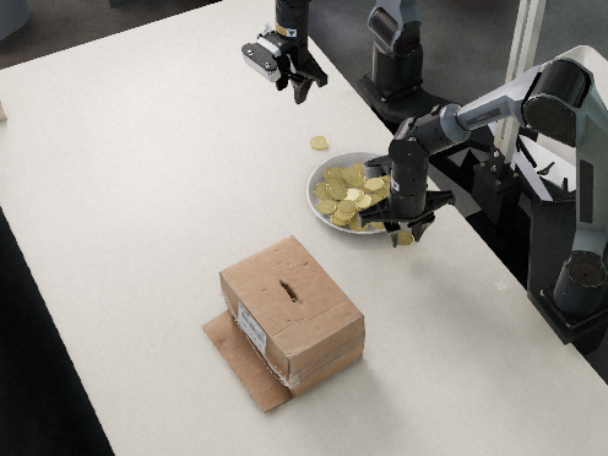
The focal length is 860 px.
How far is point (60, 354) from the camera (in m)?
2.19
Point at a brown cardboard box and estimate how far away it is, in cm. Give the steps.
Location: (315, 329)
Edges: (238, 261), (324, 379)
Size in the image = √((324 − 238)² + (379 − 261)²) = 146 px
Physical size ≈ 22.5 cm
Depth = focal length × physical size / size in the image = 860 × 22.5 / 146 = 132.5 cm
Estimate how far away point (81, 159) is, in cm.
158.8
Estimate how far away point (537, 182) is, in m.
1.56
